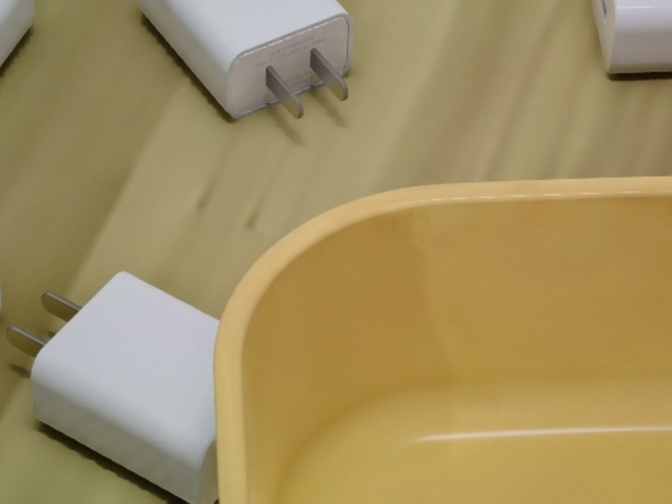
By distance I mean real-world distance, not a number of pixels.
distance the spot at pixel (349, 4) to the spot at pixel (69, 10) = 0.072 meters
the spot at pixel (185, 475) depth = 0.617 meters
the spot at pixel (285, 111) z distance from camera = 0.715 meters
